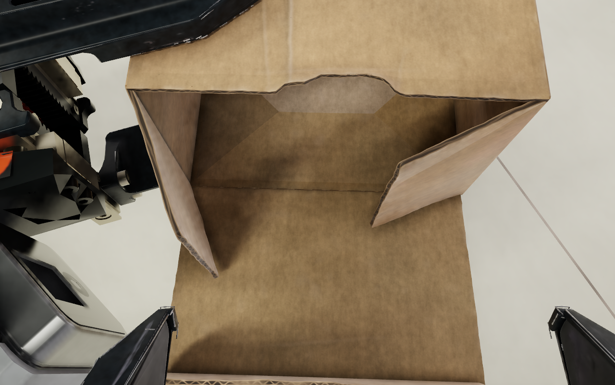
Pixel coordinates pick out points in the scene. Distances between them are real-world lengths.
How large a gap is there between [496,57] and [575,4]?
0.254 metres

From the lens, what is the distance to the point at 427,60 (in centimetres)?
12.0

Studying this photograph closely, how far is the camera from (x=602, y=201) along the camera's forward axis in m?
0.276

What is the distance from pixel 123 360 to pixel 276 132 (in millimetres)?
119

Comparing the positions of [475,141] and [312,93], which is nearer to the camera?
[475,141]

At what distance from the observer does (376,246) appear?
0.172 meters

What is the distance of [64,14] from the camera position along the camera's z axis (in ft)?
0.361

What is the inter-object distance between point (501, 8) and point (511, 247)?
0.173 metres

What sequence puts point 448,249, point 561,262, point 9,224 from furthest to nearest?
point 561,262
point 448,249
point 9,224

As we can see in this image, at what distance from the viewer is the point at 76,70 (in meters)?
0.174

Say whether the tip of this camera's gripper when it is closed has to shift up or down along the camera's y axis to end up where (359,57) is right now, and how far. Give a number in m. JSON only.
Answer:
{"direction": "up", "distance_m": 0.059}

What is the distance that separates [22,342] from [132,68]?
0.068 metres

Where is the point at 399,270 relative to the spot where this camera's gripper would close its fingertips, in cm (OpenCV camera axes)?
(2.0, 0.1, 6.4)

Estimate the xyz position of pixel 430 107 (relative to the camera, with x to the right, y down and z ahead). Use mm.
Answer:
(48, -33, 191)

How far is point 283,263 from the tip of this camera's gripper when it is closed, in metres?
0.067

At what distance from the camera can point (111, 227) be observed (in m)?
0.274

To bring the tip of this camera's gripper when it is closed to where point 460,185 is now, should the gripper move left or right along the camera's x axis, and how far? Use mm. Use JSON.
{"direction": "right", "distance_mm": 40}

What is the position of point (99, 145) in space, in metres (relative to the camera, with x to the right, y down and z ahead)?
(-0.123, -0.028, 0.291)

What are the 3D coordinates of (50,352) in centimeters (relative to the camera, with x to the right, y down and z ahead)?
(-5.9, 3.6, 11.2)

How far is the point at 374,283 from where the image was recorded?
0.545 ft

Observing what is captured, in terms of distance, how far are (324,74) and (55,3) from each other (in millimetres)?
61

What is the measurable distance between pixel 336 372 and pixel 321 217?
0.053 meters

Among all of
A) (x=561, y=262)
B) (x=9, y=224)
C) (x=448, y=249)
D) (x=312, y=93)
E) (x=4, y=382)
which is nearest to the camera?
(x=4, y=382)

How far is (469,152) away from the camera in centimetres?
13.1

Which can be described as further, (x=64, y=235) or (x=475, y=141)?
(x=64, y=235)

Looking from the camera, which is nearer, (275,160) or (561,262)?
(275,160)

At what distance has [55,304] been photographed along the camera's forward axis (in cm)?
11.4
